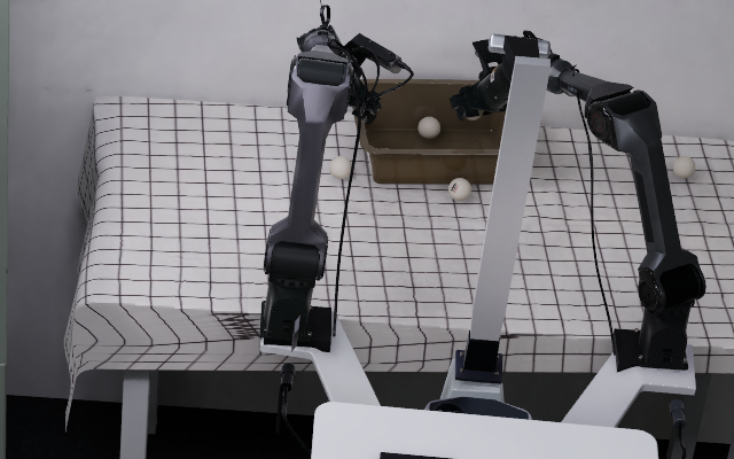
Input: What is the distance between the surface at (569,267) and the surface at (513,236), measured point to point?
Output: Roughly 0.47 m.
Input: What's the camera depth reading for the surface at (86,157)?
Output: I'd estimate 4.56 m.
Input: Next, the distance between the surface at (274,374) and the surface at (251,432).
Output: Around 0.12 m.
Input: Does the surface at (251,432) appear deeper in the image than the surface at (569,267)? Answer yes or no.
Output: Yes.
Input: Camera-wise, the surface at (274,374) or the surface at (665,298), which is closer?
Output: Looks like the surface at (665,298).
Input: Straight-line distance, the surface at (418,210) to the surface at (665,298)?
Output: Close to 0.57 m.
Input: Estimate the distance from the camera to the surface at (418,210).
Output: It's 4.37 m away.
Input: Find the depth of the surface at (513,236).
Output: I'd say 3.83 m.
